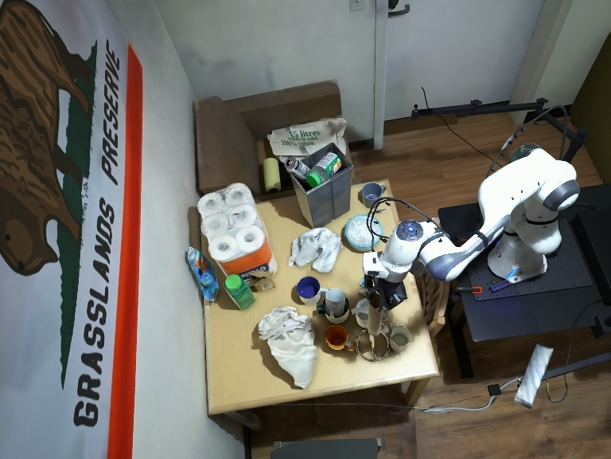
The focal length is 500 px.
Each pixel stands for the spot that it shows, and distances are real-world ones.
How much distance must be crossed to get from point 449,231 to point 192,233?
1111 millimetres

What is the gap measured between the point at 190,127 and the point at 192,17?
508mm

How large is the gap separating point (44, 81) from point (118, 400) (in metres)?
0.757

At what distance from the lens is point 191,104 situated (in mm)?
2590

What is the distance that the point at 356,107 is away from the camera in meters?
2.972

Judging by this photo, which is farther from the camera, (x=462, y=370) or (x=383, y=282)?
(x=462, y=370)

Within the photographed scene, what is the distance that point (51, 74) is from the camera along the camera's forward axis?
1151mm

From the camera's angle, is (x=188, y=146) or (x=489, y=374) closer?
(x=188, y=146)

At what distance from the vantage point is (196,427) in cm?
178.1

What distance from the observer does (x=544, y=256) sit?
199.8cm

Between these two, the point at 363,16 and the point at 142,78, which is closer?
the point at 142,78

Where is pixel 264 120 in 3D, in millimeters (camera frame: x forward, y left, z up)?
(2798, 229, 607)

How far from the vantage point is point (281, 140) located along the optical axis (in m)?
2.735

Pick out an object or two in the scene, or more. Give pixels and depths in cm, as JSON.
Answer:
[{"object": "silver-grey can", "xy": [296, 166], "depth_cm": 189.1}, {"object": "white cloth bag", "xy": [289, 330], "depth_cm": 190.8}, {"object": "green bottle", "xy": [240, 297], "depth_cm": 197.7}, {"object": "brown cardboard tube", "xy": [373, 312], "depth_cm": 155.7}, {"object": "mug", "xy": [343, 317], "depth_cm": 196.7}]

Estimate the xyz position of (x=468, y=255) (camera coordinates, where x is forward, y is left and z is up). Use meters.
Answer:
(1.302, -0.425, -0.067)

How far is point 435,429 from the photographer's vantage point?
2.503 meters

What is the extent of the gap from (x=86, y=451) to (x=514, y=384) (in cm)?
218.1

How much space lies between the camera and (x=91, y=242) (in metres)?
1.207
